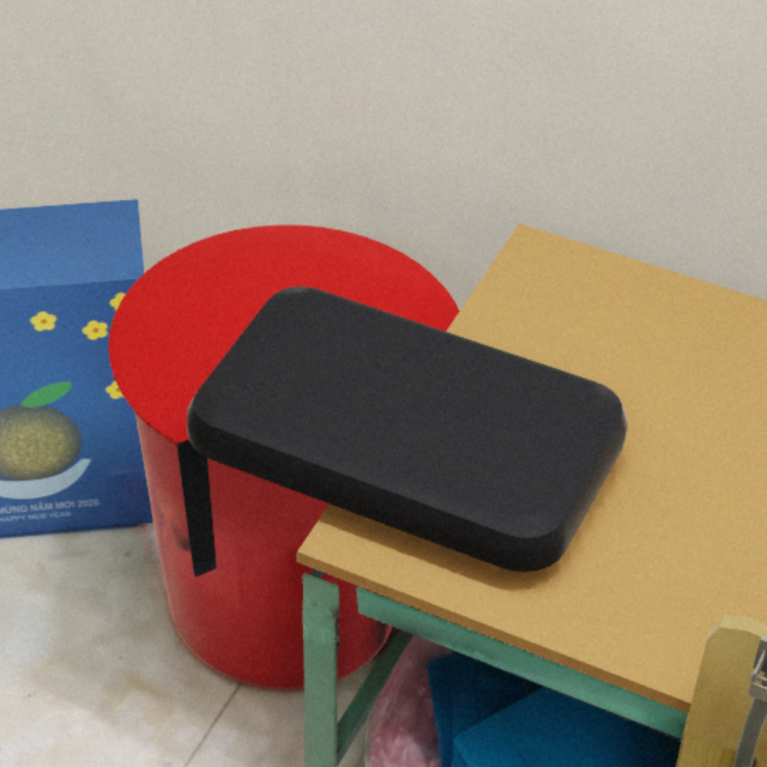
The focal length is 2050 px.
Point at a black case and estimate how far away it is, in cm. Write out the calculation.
Pixel: (365, 396)
Endpoints: (187, 433), (627, 425)
Size in pixels = √((627 − 187)² + (433 − 425)²) = 440 px
Actual size ≈ 42.2 cm
Distance from the camera = focal length × actual size / size in pixels = 2050 × 42.2 / 440 = 196.6 cm
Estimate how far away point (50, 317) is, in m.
2.402
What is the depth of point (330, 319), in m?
2.065
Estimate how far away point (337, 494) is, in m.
1.935
